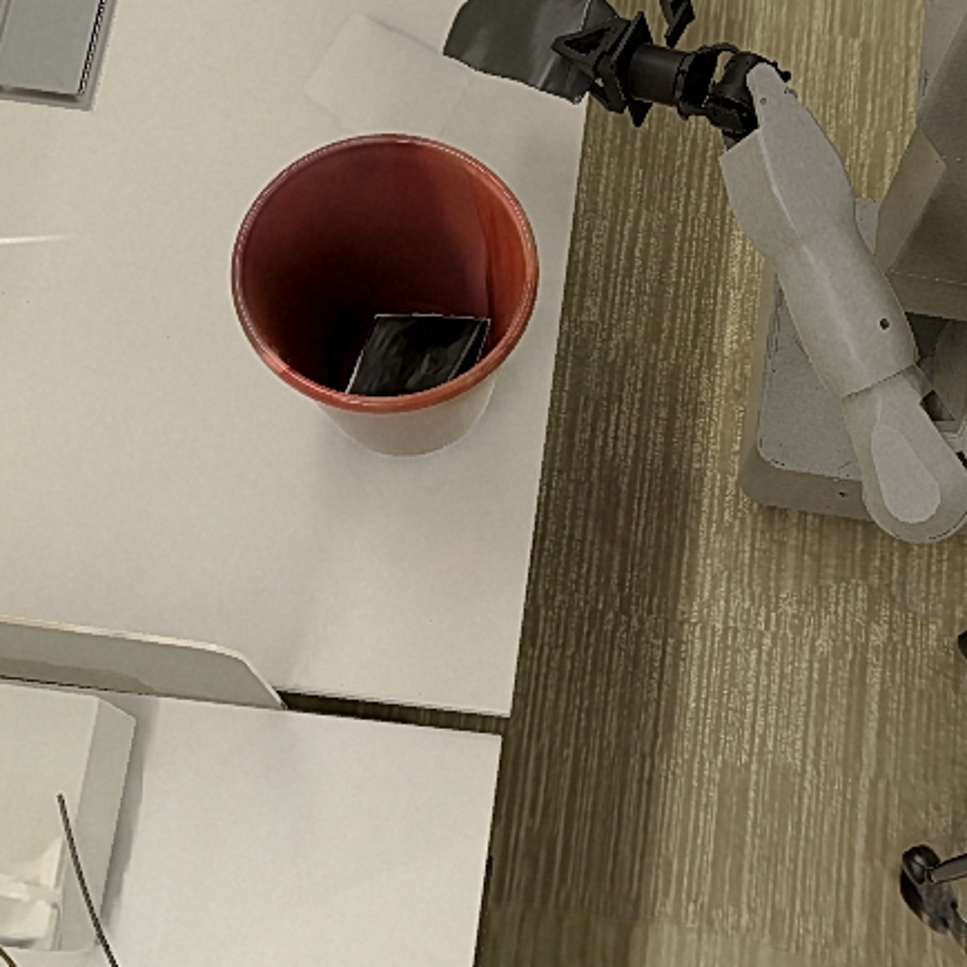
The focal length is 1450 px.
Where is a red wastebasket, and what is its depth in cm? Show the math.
Location: (295, 313)
Endpoints: (274, 178), (498, 372)
Size in pixels = √((498 − 274)² + (372 − 178)²) = 296 px
Actual size ≈ 31.0 cm
Distance = focal length × actual size / size in pixels = 1450 × 31.0 / 296 = 151.9 cm
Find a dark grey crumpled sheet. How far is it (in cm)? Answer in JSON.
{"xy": [533, 14], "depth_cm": 154.3}
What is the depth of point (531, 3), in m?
1.550
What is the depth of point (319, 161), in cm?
147.6
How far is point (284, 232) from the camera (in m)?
1.511
